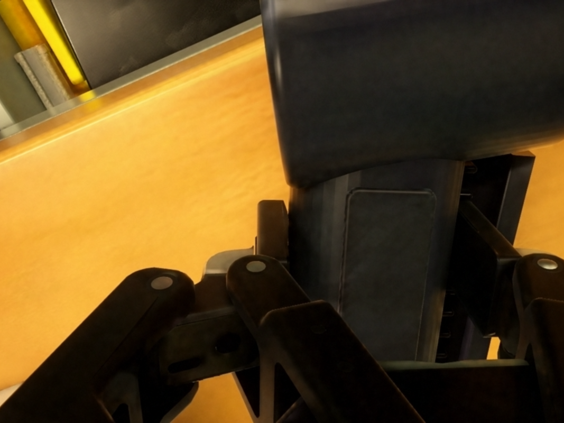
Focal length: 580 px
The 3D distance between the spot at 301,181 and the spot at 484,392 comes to 0.062 m.
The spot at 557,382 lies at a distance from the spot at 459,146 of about 0.060 m.
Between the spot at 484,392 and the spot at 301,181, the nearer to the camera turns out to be the spot at 484,392.
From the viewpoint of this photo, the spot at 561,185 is 0.218 m away.
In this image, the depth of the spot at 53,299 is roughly 0.238 m.
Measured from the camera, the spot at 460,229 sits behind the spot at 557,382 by 0.071 m.
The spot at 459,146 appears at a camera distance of 0.126 m.
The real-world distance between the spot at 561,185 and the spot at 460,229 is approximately 0.091 m.
